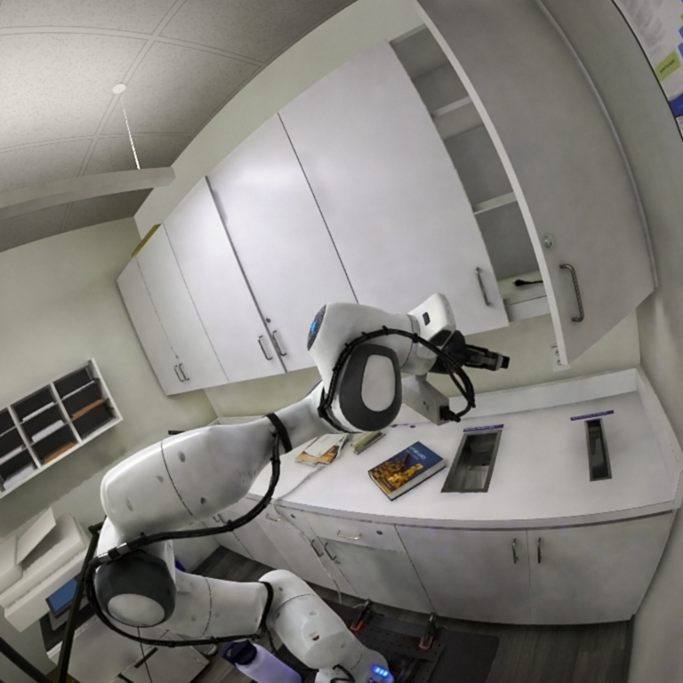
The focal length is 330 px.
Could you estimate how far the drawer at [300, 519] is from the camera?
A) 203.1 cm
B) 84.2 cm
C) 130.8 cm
C
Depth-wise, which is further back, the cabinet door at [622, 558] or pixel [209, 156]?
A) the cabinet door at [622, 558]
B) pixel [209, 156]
B
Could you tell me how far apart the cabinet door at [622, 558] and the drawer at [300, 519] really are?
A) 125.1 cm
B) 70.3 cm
A
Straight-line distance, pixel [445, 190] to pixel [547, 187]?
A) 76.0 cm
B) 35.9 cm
B
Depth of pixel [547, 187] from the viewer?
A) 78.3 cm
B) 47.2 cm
B
